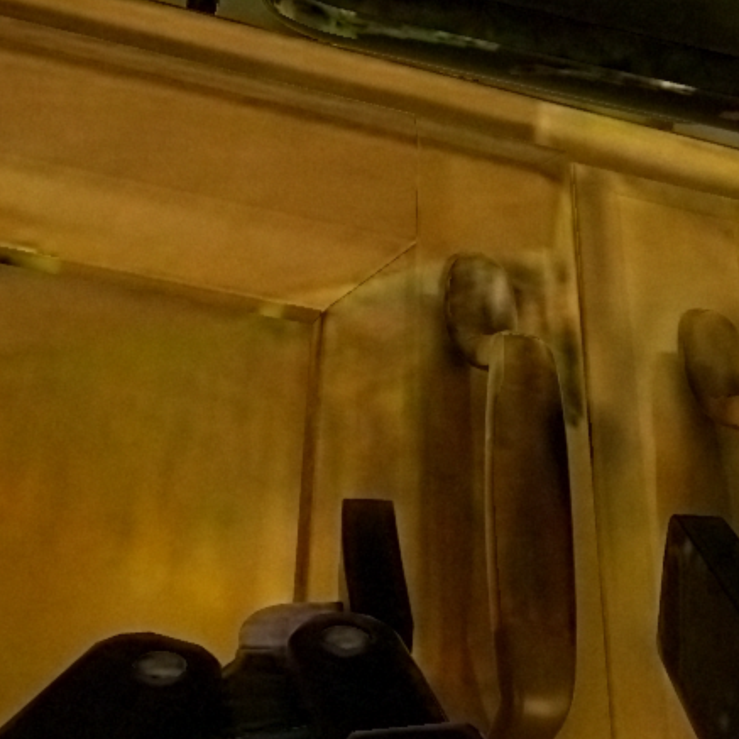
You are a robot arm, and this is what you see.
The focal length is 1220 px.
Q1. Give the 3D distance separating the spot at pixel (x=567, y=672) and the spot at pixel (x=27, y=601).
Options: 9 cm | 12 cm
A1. 9 cm

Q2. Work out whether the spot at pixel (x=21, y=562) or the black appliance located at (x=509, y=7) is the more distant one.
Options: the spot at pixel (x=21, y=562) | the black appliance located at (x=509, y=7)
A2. the black appliance located at (x=509, y=7)

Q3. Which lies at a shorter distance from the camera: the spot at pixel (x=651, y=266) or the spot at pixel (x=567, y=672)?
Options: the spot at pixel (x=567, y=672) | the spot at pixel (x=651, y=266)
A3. the spot at pixel (x=567, y=672)

